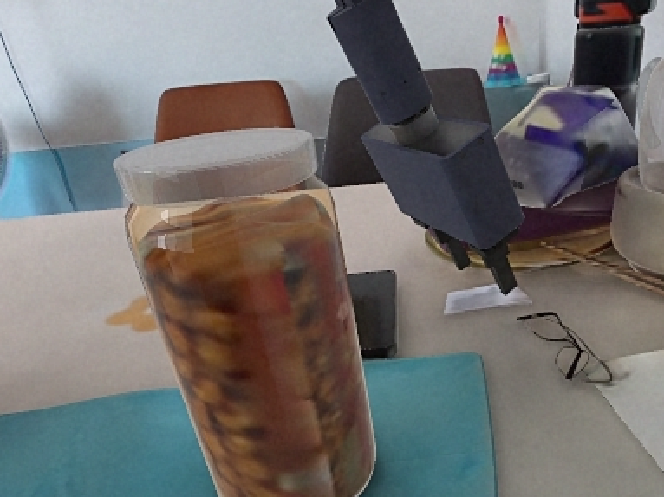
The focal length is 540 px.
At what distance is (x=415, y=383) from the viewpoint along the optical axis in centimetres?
41.0

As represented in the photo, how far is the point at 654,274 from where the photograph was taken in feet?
1.654

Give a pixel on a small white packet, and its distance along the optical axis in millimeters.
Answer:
[453, 300], 535 millimeters

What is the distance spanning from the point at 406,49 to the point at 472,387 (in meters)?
0.251

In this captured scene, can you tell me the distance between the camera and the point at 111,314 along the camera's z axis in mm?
641

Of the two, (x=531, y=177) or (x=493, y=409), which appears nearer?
(x=493, y=409)

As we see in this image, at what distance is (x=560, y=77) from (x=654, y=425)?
4.729 feet

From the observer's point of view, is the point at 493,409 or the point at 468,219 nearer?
the point at 493,409

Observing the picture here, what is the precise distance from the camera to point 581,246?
23.59 inches

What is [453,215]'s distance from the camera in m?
0.429

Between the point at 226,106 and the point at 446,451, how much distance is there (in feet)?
4.949

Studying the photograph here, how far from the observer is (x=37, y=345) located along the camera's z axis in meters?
0.595

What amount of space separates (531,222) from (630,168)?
12.0cm

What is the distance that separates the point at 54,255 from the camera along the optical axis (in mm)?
876

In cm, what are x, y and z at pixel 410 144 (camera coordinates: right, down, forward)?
(6.6, -7.9, 44.0)

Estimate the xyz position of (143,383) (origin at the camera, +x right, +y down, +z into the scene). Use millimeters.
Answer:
(-156, 120, 489)

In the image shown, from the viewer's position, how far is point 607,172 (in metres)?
0.559

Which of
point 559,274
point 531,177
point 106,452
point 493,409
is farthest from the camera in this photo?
point 559,274
